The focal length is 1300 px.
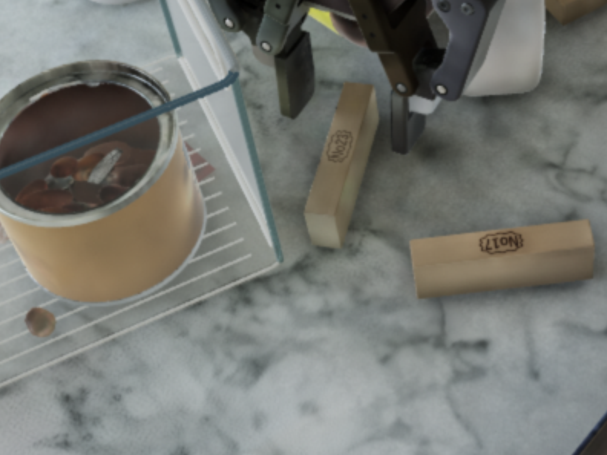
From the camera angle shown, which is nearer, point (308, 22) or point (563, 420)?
point (563, 420)

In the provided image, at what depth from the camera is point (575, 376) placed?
521mm

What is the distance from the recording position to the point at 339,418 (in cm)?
52.5

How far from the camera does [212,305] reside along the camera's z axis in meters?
0.56

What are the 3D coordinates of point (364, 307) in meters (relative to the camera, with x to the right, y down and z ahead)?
(0.026, 0.034, 0.554)

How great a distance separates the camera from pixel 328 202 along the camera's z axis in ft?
1.82

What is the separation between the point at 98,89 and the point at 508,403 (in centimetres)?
22.3

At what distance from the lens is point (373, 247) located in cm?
57.1

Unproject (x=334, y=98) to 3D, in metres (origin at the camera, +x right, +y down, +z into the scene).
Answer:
(0.015, -0.062, 0.623)

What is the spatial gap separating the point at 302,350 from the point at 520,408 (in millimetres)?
94

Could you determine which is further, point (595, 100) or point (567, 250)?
point (595, 100)

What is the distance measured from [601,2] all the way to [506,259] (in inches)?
6.74

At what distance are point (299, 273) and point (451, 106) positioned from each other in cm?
11.3

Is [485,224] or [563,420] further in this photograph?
[485,224]

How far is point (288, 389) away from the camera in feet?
1.76

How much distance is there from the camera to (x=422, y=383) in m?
0.53

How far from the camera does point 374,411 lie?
1.721 ft

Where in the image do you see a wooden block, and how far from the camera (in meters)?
(459, 262), 0.530 meters
